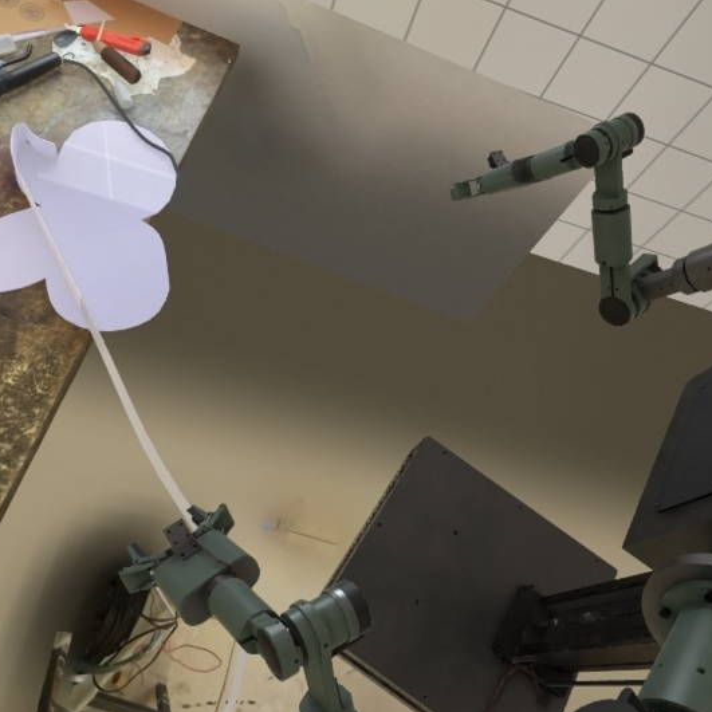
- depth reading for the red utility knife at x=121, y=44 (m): 1.46
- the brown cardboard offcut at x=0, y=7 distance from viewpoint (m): 1.44
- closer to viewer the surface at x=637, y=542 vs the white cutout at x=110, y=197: surface at x=637, y=542
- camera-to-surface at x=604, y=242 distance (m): 1.13
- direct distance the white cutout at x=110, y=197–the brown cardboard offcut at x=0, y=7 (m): 0.52
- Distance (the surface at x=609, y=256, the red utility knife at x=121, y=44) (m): 1.11
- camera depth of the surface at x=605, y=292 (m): 1.21
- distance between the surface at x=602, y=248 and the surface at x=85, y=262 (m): 0.92
